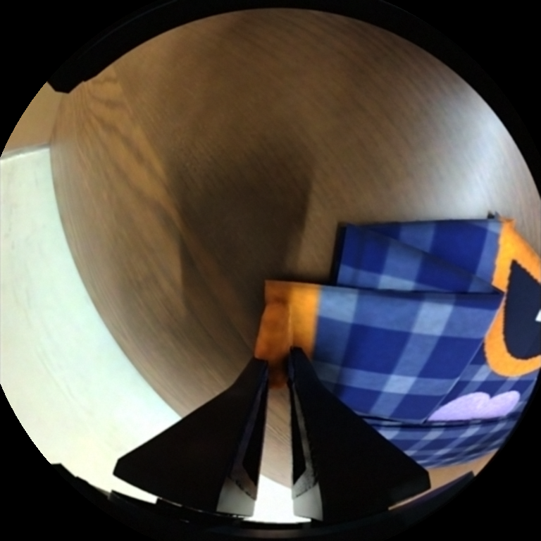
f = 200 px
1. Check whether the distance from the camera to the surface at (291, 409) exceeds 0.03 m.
yep
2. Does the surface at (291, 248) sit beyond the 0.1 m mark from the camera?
nope
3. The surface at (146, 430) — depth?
0.245 m
